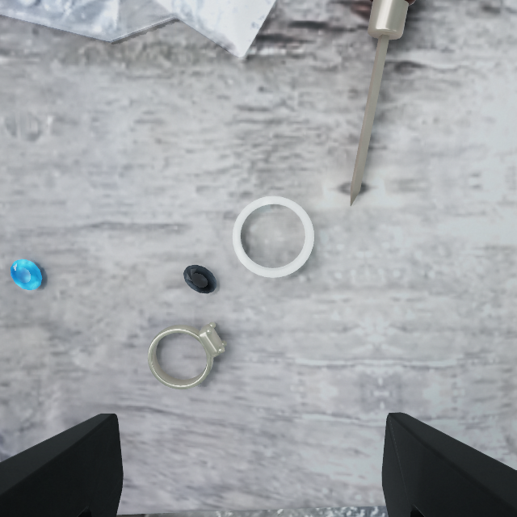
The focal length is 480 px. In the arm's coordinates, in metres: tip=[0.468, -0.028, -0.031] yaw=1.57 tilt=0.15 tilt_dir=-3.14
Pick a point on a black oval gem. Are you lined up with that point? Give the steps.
Black oval gem: at (197, 272)
Going straight down, the gripper lands at: (254, 346)
Offset right in the picture ~ -0.015 m
Offset up in the picture ~ 0.021 m
Picture right, in the arm's axes = (cos(yaw), sin(yaw)) = (cos(1.57), sin(1.57)) = (0.001, 1.000)
Picture up, in the arm's axes = (-sin(yaw), cos(yaw)) = (-1.000, 0.001)
Move = offset right * picture right + offset up * picture up = -0.015 * (0.001, 1.000) + 0.021 * (-1.000, 0.001) = (-0.021, -0.015) m
Target = tip + move = (0.468, -0.028) + (-0.021, -0.015) = (0.447, -0.043) m
Length of the move = sqrt((-0.021)**2 + (-0.015)**2) = 0.026 m
Lined up (within 0.02 m)? 0.026 >= 0.02, so no
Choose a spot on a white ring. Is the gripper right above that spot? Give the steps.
White ring: at (289, 269)
Going straight down, the gripper lands at: (254, 346)
Offset right in the picture ~ 0.009 m
Offset up in the picture ~ 0.022 m
Picture right, in the arm's axes = (cos(yaw), sin(yaw)) = (cos(1.57), sin(1.57)) = (0.001, 1.000)
Picture up, in the arm's axes = (-sin(yaw), cos(yaw)) = (-1.000, 0.001)
Move = offset right * picture right + offset up * picture up = 0.009 * (0.001, 1.000) + 0.022 * (-1.000, 0.001) = (-0.022, 0.009) m
Target = tip + move = (0.468, -0.028) + (-0.022, 0.009) = (0.446, -0.019) m
Length of the move = sqrt((-0.022)**2 + 0.009**2) = 0.024 m
Lined up (within 0.02 m)? 0.024 >= 0.02, so no
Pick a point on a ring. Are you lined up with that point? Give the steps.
Ring: at (205, 339)
Going straight down, the gripper lands at: (254, 346)
Offset right in the picture ~ -0.012 m
Offset up in the picture ~ 0.004 m
Picture right, in the arm's axes = (cos(yaw), sin(yaw)) = (cos(1.57), sin(1.57)) = (0.001, 1.000)
Picture up, in the arm's axes = (-sin(yaw), cos(yaw)) = (-1.000, 0.001)
Move = offset right * picture right + offset up * picture up = -0.012 * (0.001, 1.000) + 0.004 * (-1.000, 0.001) = (-0.004, -0.012) m
Target = tip + move = (0.468, -0.028) + (-0.004, -0.012) = (0.464, -0.040) m
Length of the move = sqrt((-0.004)**2 + (-0.012)**2) = 0.013 m
Lined up (within 0.02 m)? 0.013 < 0.02, so yes
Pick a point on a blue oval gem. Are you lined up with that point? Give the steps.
Blue oval gem: at (24, 271)
Going straight down, the gripper lands at: (254, 346)
Offset right in the picture ~ -0.060 m
Offset up in the picture ~ 0.021 m
Picture right, in the arm's axes = (cos(yaw), sin(yaw)) = (cos(1.57), sin(1.57)) = (0.001, 1.000)
Picture up, in the arm's axes = (-sin(yaw), cos(yaw)) = (-1.000, 0.001)
Move = offset right * picture right + offset up * picture up = -0.060 * (0.001, 1.000) + 0.021 * (-1.000, 0.001) = (-0.021, -0.060) m
Target = tip + move = (0.468, -0.028) + (-0.021, -0.060) = (0.447, -0.088) m
Length of the move = sqrt((-0.021)**2 + (-0.060)**2) = 0.064 m
Lined up (within 0.02 m)? 0.064 >= 0.02, so no
